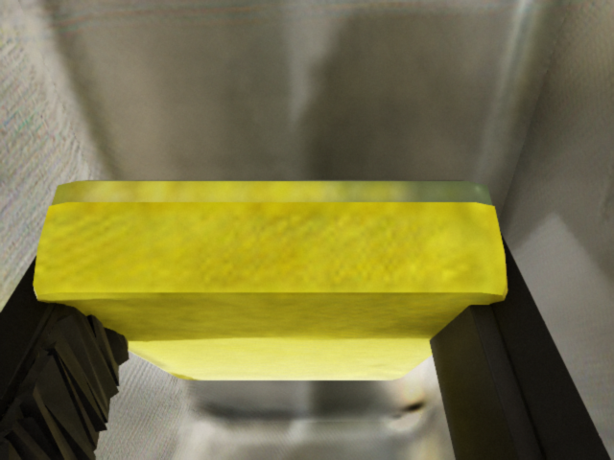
Of the surface at (268,126) and the surface at (231,254), which is a longer way from the camera?
the surface at (268,126)
What distance is the surface at (321,365) from the camera at? Round it. Say it as you would aloud.
fifteen centimetres
Tell me the distance from the viewpoint to the surface at (92,219). Round it. Say it as you would aloud.
eight centimetres
quick q: the surface at (340,19) under 7 centimetres from the cam?
no
Let me know the depth of the surface at (505,283). Round it. Say it as you would aloud.
eight centimetres
Could you estimate how far the surface at (316,198) is from the camera? Round it. Say it as you would aloud.
eight centimetres
